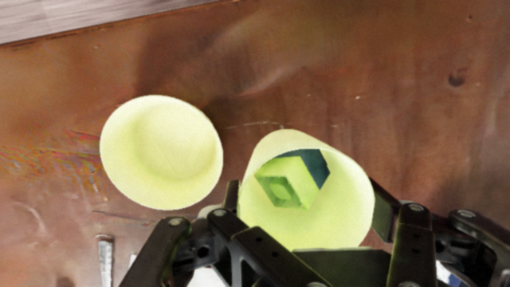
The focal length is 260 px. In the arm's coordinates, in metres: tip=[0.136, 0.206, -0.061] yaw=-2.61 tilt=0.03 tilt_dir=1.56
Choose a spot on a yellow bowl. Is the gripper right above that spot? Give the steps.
Yellow bowl: at (169, 139)
Going straight down, the gripper lands at: (293, 179)
Error right in the picture: about -0.123 m
Error up in the picture: about -0.006 m (measured in the arm's xy plane; from this camera angle, the point appears above the landing spot)
Picture right, in the arm's axes = (cos(yaw), sin(yaw)) = (cos(-2.61), sin(-2.61)) = (-0.862, -0.507)
Picture up, in the arm's axes = (-sin(yaw), cos(yaw)) = (0.507, -0.862)
Move = error right * picture right + error up * picture up = -0.123 * (-0.862, -0.507) + (-0.006) * (0.507, -0.862) = (0.103, 0.068) m
Target = tip + move = (0.136, 0.206) + (0.103, 0.068) = (0.239, 0.274) m
Distance to move = sqrt(0.103^2 + 0.068^2) = 0.123 m
Lined up (within 0.02 m)? 0.123 >= 0.02, so no
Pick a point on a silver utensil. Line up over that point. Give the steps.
Silver utensil: at (104, 258)
Going straight down, the gripper lands at: (293, 179)
Error right in the picture: about -0.228 m
Error up in the picture: about -0.169 m
Picture right, in the arm's axes = (cos(yaw), sin(yaw)) = (cos(-2.61), sin(-2.61)) = (-0.862, -0.507)
Picture up, in the arm's axes = (-sin(yaw), cos(yaw)) = (0.507, -0.862)
Move = error right * picture right + error up * picture up = -0.228 * (-0.862, -0.507) + (-0.169) * (0.507, -0.862) = (0.111, 0.261) m
Target = tip + move = (0.136, 0.206) + (0.111, 0.261) = (0.247, 0.467) m
Distance to move = sqrt(0.111^2 + 0.261^2) = 0.284 m
Lined up to begin with (within 0.02 m)? 0.284 >= 0.02, so no
